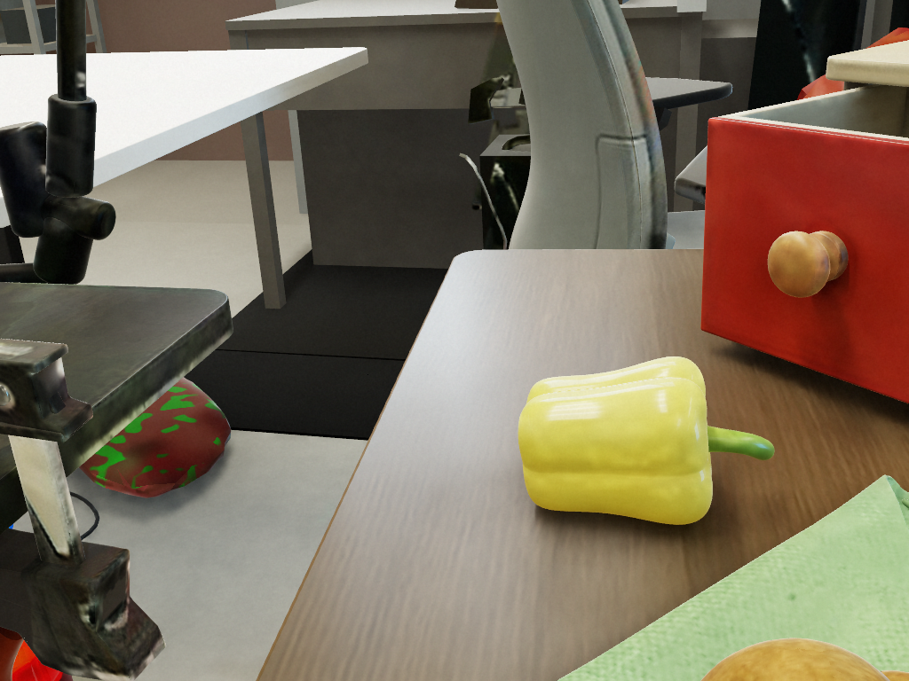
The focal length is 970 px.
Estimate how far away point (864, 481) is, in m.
0.31
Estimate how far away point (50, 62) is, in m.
1.37
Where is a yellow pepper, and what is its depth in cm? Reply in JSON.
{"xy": [652, 462], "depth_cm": 27.4}
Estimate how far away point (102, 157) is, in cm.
74.6
